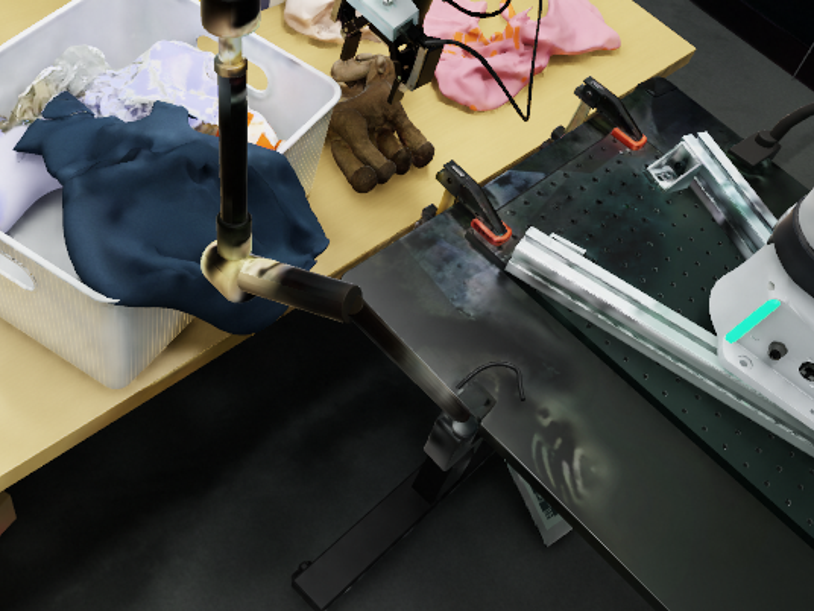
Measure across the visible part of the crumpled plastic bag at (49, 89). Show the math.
Real size ≈ 11.5 cm
Endpoints: (15, 116), (99, 51)
Size in the image = √((99 − 15)² + (116 − 51)²) = 106 px
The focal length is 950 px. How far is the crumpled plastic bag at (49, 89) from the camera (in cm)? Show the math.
Depth = focal length × real size ÷ size in the image = 950 × 11.5 ÷ 106 = 103.1 cm
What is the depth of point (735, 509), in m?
0.91
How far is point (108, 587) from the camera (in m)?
1.56
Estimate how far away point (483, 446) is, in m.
1.76
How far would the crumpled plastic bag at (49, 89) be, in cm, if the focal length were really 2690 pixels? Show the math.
Depth = focal length × real size ÷ size in the image = 2690 × 11.5 ÷ 106 = 291.8 cm
